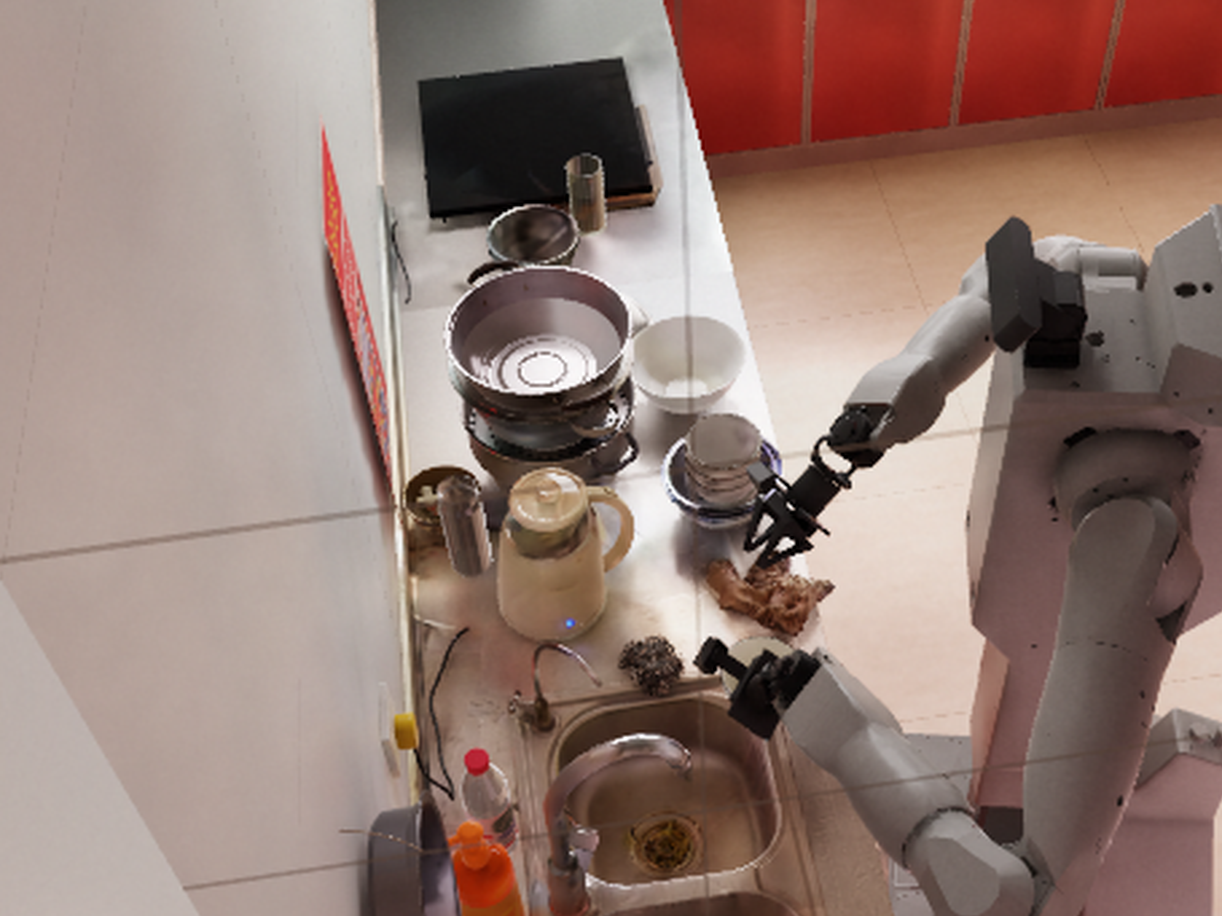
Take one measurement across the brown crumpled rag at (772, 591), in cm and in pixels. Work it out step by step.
True size ≈ 17.1 cm
Edges: (710, 564), (813, 609)
Apparent size = √((813 - 710)² + (609 - 564)²) = 112 px
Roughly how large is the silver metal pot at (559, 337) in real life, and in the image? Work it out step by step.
True size ≈ 26.8 cm
Edges: (446, 327), (625, 349)
Apparent size = √((625 - 446)² + (349 - 327)²) = 180 px
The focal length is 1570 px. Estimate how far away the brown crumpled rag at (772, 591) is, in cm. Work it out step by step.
Distance = focal length × true size / apparent size = 1570 × 17.1 / 112 = 239.7 cm
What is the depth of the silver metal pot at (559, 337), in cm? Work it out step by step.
Distance = focal length × true size / apparent size = 1570 × 26.8 / 180 = 233.8 cm
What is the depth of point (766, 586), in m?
2.322
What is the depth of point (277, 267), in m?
1.594
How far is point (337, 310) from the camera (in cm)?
204.1
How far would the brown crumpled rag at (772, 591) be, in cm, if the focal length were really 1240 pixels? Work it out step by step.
Distance = focal length × true size / apparent size = 1240 × 17.1 / 112 = 189.3 cm
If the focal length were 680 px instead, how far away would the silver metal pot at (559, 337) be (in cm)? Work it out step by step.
Distance = focal length × true size / apparent size = 680 × 26.8 / 180 = 101.2 cm
